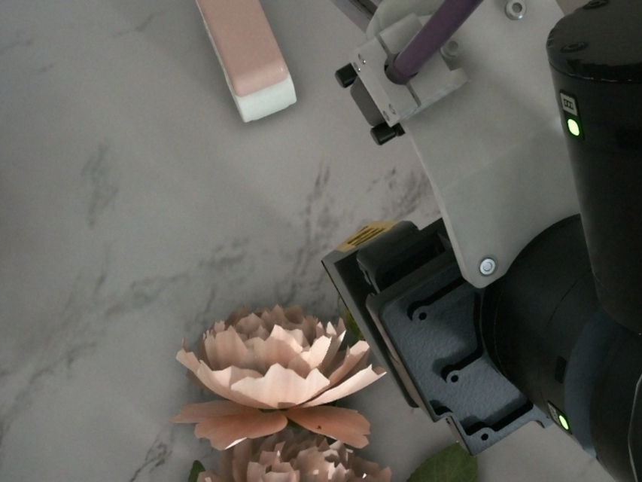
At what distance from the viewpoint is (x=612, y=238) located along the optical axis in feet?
0.686

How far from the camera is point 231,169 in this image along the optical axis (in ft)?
1.629

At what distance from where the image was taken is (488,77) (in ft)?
0.940

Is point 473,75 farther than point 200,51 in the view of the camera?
No

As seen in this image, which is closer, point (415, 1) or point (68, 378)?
point (415, 1)

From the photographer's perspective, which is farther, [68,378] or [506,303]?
[68,378]

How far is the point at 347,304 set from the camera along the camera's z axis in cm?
36.9

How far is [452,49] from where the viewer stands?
0.286m

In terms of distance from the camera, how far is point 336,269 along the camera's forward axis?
33.5cm

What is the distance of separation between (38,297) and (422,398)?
9.15 inches

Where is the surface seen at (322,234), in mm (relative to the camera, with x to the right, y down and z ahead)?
(1, -3, 483)

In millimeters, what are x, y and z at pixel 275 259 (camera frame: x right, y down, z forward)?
(-20, 8, 481)

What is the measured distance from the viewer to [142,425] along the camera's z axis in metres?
0.461

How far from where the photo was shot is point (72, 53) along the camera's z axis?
0.524 meters

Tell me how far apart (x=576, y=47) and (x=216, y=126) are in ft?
1.042

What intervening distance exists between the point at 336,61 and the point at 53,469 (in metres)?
0.220

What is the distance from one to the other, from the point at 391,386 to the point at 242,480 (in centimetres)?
7.8
